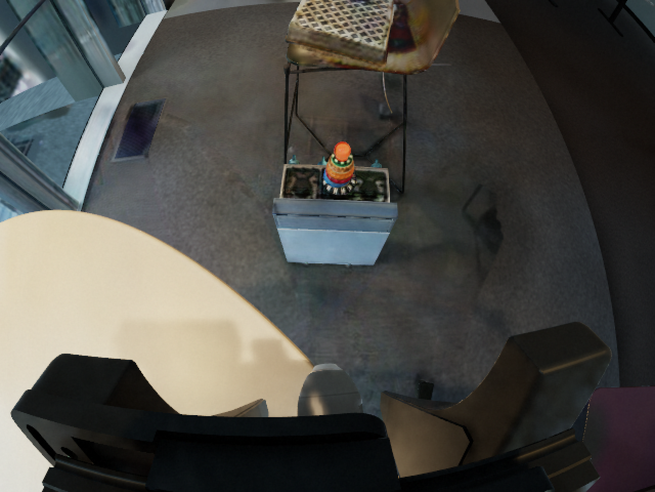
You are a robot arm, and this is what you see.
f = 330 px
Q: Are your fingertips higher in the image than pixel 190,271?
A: no
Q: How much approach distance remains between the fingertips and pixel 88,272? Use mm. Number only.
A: 150
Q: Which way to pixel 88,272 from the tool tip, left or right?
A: left
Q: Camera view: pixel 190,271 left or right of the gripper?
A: left
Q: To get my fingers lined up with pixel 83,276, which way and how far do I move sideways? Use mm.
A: 238 to the left
